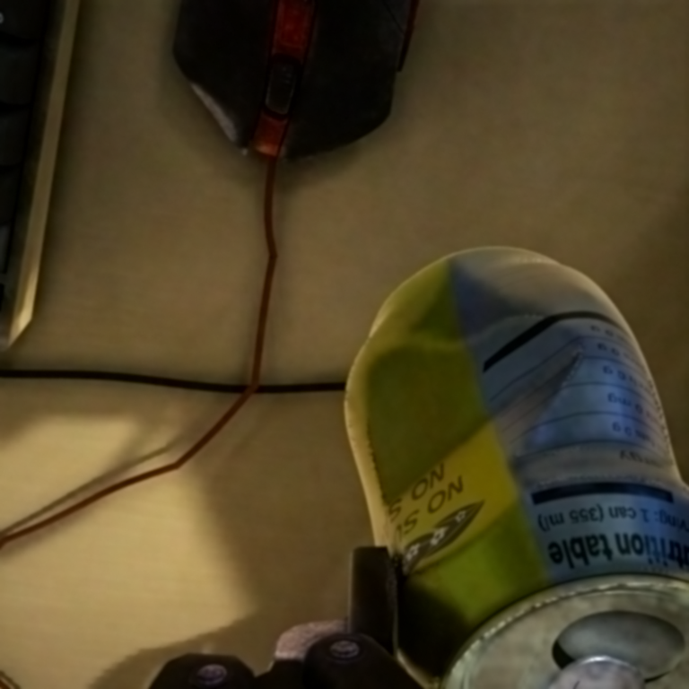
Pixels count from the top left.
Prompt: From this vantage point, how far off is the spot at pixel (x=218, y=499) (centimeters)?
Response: It's 34.9 centimeters away.

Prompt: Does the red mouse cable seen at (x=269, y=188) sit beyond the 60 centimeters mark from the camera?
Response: no

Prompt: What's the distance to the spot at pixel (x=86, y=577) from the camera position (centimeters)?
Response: Around 37.8 centimeters.

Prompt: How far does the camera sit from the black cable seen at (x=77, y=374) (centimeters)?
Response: 31.2 centimeters, roughly.

